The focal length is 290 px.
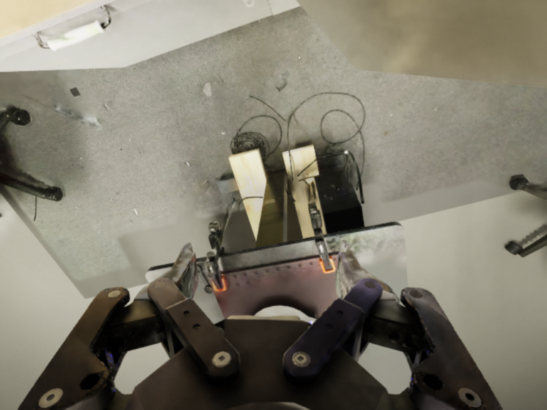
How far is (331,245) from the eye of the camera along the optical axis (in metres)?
0.63

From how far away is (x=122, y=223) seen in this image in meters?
1.58

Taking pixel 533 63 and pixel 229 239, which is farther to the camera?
pixel 229 239

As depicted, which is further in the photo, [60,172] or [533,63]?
[60,172]

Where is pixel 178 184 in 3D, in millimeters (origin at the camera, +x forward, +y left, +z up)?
(1459, 479, 102)

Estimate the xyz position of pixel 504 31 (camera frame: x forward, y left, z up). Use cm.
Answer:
(7.0, -5.6, 4.2)

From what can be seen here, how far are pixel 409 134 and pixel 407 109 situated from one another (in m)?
0.11

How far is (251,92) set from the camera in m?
1.25

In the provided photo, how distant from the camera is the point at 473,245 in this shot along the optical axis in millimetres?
1541

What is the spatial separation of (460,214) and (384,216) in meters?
0.37

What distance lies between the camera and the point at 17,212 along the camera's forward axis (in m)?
1.57

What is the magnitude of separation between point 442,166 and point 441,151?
7.5cm

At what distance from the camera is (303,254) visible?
64.6 cm

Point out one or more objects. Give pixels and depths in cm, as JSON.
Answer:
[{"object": "office chair", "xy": [11, 181], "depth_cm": 135.9}]

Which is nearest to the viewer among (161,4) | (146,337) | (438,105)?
(146,337)

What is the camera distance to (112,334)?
4.72 inches

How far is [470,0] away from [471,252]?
1829 millimetres

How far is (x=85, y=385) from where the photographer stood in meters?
0.09
